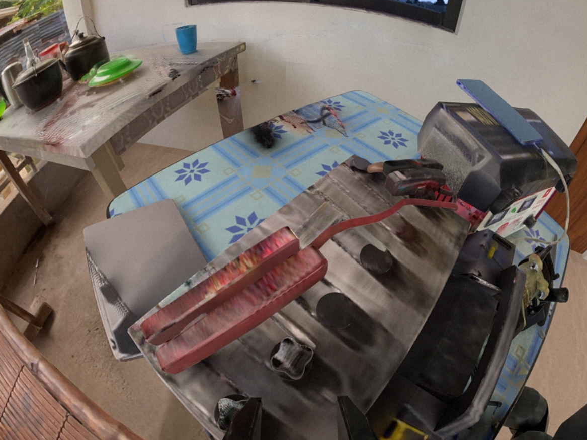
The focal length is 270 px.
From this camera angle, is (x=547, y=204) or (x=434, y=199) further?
(x=547, y=204)

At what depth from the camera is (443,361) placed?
181mm

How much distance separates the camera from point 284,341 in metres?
0.134

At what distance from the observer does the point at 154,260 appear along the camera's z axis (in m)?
0.402

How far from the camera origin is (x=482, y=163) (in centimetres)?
26.7

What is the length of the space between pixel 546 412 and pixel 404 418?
19.58 inches

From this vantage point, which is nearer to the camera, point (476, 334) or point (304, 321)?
point (304, 321)

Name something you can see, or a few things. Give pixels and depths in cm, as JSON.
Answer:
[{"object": "black cooking pot", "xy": [31, 90], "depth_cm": 61.2}, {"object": "red clamp", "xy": [243, 280], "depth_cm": 12.9}, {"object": "black kettle", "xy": [76, 65], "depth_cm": 79.6}, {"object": "smartphone", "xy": [529, 134], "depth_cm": 29.3}]

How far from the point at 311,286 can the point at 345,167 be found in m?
0.148

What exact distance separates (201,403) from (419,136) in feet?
1.367

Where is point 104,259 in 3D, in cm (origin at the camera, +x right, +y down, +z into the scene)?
(-33.2, 6.6, 39.9)

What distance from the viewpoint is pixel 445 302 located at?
0.224 meters

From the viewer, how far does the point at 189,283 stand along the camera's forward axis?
0.542ft

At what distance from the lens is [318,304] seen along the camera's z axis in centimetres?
15.8

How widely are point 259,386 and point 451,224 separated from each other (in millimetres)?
195

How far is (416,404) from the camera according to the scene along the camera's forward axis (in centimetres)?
15.4

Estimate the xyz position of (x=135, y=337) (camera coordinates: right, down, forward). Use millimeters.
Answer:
(-97, 71, 137)

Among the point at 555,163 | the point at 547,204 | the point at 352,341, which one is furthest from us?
the point at 547,204
